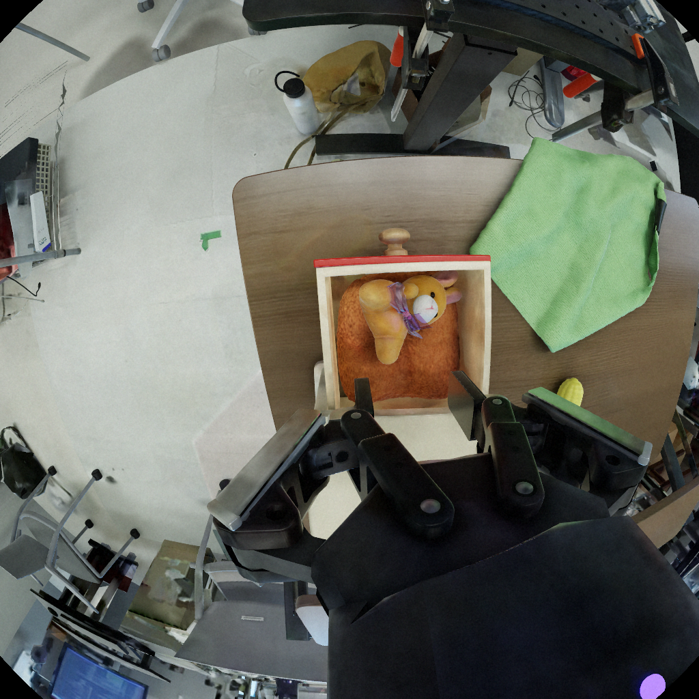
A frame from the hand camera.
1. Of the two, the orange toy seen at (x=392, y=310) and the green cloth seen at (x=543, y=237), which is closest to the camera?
the orange toy
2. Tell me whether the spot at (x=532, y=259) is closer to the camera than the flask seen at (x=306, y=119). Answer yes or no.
yes
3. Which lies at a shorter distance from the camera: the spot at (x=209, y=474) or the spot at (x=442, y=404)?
the spot at (x=442, y=404)
